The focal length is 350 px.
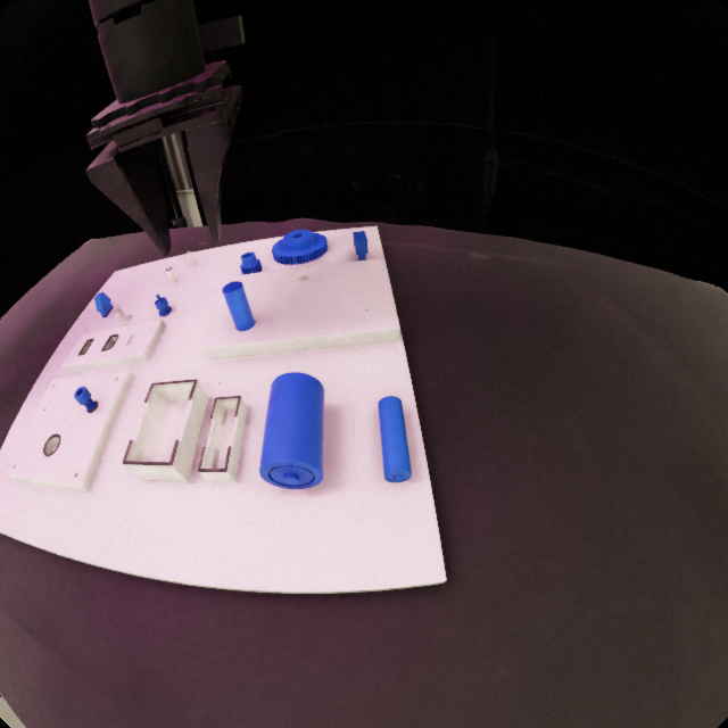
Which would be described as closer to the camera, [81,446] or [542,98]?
[81,446]

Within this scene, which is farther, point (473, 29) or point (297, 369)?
point (473, 29)

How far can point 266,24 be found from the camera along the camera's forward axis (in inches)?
19.78

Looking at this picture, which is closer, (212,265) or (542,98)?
(212,265)

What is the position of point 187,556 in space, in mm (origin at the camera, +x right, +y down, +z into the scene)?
(-95, 104, 151)

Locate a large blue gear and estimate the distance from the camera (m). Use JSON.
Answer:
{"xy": [302, 241], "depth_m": 0.349}

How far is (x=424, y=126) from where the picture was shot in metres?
0.674

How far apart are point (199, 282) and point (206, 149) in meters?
0.227

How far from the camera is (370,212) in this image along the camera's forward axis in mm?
847

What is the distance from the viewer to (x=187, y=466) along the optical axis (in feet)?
0.612

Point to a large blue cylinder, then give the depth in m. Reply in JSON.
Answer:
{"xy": [302, 457], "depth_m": 0.160}

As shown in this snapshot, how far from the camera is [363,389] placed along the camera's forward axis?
0.227 metres

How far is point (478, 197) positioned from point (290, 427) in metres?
0.831

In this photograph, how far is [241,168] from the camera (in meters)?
0.771

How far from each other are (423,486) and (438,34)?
0.869 meters

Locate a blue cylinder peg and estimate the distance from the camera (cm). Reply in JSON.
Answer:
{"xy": [238, 294], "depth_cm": 23.7}

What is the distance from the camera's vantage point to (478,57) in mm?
539

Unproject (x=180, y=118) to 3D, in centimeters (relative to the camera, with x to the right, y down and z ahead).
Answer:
(-9.9, -13.2, 13.7)

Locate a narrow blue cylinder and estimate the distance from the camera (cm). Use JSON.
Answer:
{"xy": [395, 428], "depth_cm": 18.7}

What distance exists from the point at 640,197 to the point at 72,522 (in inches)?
43.19

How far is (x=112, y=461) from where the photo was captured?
7.62 inches
